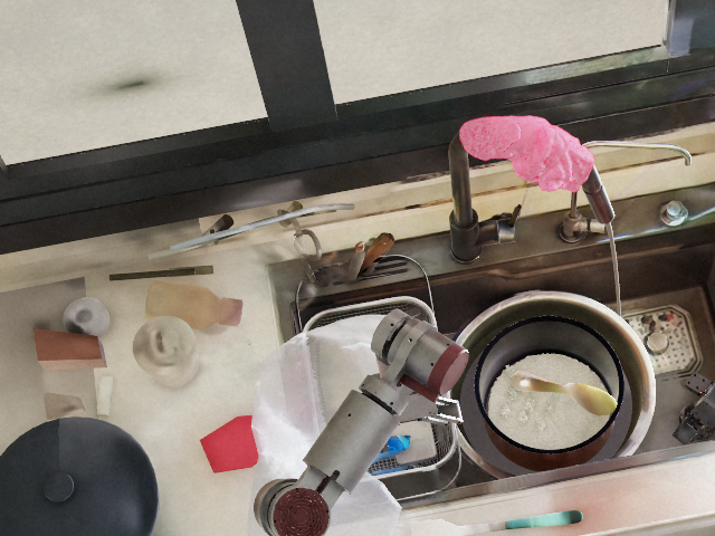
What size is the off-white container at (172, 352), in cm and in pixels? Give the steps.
True size ~ 11.6 cm
Edge pixels: (143, 325), (194, 376)
Size in the image = sqrt((194 - 143)**2 + (376 - 325)**2) = 72 px
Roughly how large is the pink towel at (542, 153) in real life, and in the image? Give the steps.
True size ~ 18.2 cm
Edge pixels: (472, 119), (588, 176)
Size in the image = sqrt((588 - 472)**2 + (176 - 119)**2) = 129 px
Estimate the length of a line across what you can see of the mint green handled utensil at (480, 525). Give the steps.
True size ~ 25.4 cm
Edge pixels: (411, 530), (582, 518)
Size in the image = sqrt((582 - 411)**2 + (530 - 518)**2) = 171 px
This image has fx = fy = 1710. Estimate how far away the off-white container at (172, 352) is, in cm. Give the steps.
Distance from the camera = focal length * true size / size in the image = 1710 * 11.6 / 72 = 275.5 cm
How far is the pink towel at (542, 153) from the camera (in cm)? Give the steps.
Distance from the camera = focal length * true size / size in the image = 1710 * 18.2 / 129 = 241.3 cm
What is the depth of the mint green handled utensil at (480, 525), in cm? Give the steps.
Distance from the camera = focal length * true size / size in the image = 1710 * 25.4 / 171 = 254.0 cm
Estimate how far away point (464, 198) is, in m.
2.568
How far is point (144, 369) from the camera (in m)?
2.614
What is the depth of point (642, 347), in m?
2.770
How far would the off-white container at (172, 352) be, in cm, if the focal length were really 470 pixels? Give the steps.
Distance from the camera = focal length * true size / size in the image = 470 * 11.6 / 72 = 75.7 cm
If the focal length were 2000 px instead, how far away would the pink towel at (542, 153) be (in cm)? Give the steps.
Distance from the camera = focal length * true size / size in the image = 2000 * 18.2 / 129 = 282.2 cm
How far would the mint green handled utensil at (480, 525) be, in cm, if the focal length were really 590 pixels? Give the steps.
Distance from the camera = focal length * true size / size in the image = 590 * 25.4 / 171 = 87.6 cm
